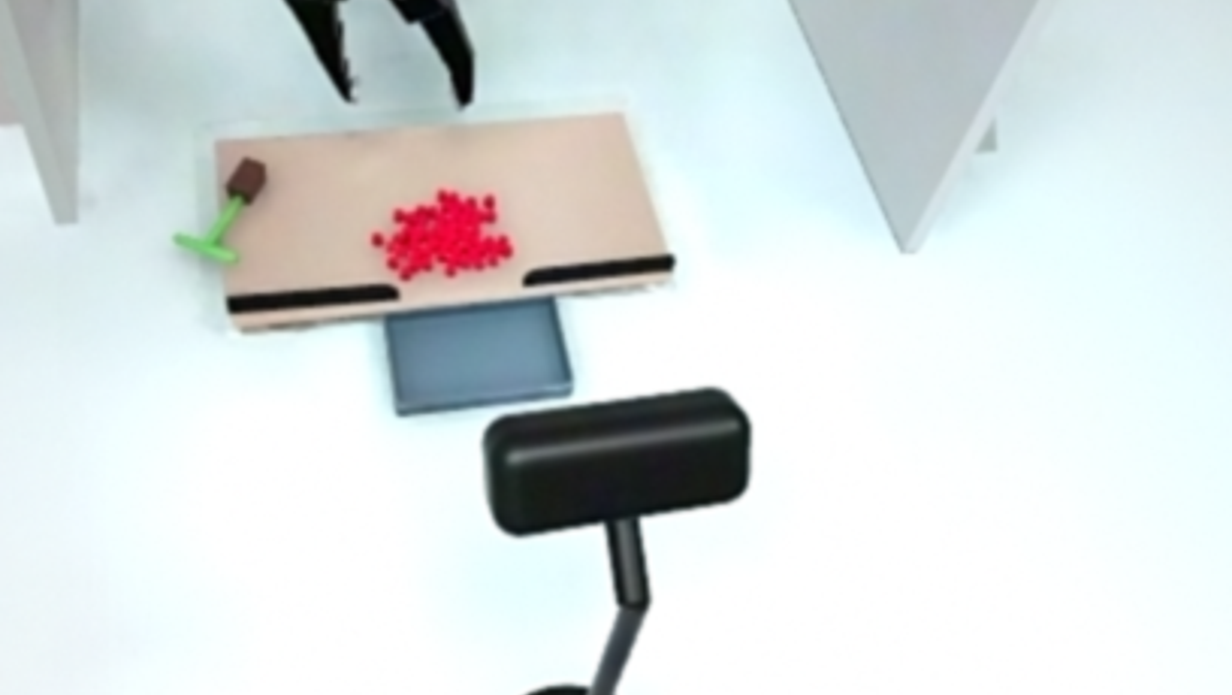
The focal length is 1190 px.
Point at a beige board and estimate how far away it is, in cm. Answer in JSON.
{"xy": [303, 264], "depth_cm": 56.4}
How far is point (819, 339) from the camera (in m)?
0.61
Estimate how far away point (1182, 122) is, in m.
0.75
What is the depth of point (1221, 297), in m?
0.67
